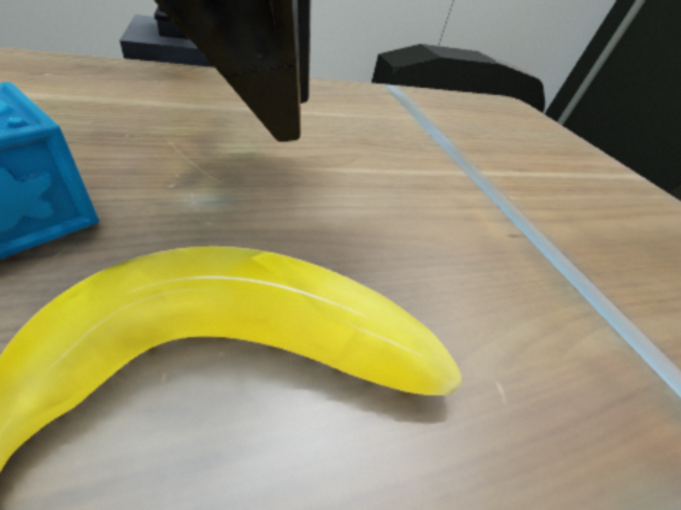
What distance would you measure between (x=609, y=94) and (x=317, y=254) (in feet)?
5.90

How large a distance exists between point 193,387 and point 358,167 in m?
0.20

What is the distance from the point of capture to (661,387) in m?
0.17

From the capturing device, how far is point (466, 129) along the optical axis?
1.220 ft

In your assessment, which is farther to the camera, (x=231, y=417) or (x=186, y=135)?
(x=186, y=135)

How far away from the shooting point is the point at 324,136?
0.962ft

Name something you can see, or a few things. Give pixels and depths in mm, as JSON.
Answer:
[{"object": "yellow banana", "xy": [105, 330], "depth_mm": 100}, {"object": "blue block", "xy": [12, 180], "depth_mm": 128}]

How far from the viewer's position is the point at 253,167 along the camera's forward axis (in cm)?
23.5

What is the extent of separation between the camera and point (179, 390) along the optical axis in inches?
4.71

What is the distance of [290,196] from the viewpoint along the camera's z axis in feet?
0.72

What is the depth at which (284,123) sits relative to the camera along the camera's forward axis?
5.43 inches

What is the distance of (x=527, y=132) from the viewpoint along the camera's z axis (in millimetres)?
403

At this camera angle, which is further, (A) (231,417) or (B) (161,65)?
(B) (161,65)

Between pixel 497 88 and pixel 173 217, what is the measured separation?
151.0cm

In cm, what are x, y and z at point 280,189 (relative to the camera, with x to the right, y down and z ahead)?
(-4.3, -4.6, 22.3)

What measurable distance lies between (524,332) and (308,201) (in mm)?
148

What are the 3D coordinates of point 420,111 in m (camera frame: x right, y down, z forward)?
(0.092, -0.170, 0.387)
